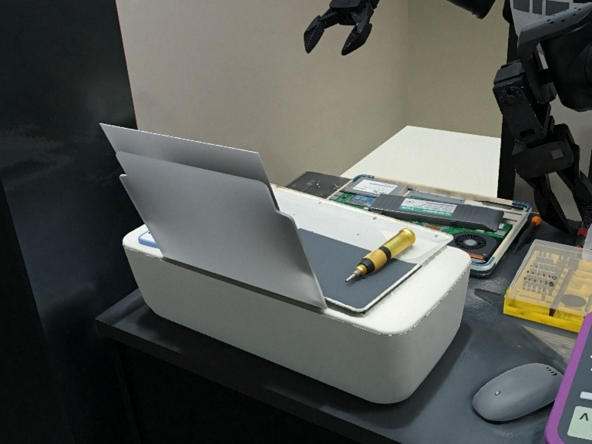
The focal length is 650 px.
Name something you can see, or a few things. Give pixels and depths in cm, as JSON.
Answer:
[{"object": "dark grey laptop battery", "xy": [485, 217], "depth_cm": 104.1}, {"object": "white printer", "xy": [257, 275], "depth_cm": 73.0}, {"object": "hard drive", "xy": [366, 184], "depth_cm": 121.9}, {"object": "gold screwdriver handle", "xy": [388, 253], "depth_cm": 77.3}, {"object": "grey mouse", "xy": [534, 388], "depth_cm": 70.6}, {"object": "printer paper", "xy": [236, 166], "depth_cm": 60.4}]

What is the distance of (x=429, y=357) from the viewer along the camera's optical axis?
0.734 meters

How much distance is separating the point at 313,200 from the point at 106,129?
356 mm

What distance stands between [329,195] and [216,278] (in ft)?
1.661

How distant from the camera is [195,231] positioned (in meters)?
0.734

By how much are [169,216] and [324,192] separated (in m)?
0.559

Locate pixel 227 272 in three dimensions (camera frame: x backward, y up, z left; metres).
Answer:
(-0.765, -0.059, 0.081)

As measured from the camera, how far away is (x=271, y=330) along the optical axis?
2.508 ft

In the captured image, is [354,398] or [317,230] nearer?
[354,398]

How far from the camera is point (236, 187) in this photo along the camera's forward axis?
623 mm

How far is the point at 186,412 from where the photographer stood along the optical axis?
92.5cm

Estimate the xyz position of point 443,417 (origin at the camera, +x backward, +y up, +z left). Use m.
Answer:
(-0.712, -0.213, -0.161)

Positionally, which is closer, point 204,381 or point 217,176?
point 217,176

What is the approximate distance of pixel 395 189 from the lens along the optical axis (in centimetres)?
119.2

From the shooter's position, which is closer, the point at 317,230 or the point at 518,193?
the point at 317,230

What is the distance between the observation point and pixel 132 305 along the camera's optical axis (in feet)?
3.134

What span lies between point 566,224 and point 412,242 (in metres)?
0.355

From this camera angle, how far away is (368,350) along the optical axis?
683mm
